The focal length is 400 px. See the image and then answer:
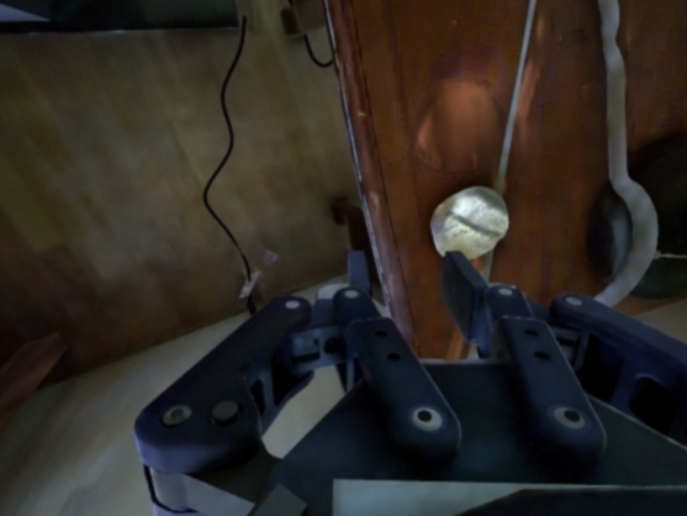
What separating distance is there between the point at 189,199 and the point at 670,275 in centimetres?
73.9

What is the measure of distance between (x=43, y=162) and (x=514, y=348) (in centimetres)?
86.3

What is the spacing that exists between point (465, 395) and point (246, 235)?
777mm

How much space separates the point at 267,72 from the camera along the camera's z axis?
0.717 metres

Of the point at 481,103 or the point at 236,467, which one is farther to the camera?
the point at 481,103

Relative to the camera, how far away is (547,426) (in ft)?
0.231

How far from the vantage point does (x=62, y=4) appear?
557 millimetres

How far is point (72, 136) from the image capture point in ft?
2.285

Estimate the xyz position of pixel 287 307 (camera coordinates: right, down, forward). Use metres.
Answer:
(-0.016, 0.014, 0.117)

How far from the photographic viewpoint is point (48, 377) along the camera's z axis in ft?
2.813

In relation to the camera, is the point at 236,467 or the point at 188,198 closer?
the point at 236,467

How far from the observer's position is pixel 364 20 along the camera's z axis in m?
0.256

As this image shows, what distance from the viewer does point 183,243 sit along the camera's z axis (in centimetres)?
80.6

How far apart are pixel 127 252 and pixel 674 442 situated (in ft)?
2.853

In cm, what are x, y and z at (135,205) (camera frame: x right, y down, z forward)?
(-40.2, -10.2, 76.0)

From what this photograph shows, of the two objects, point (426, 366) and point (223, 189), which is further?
point (223, 189)

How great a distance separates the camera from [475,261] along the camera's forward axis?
34.3cm
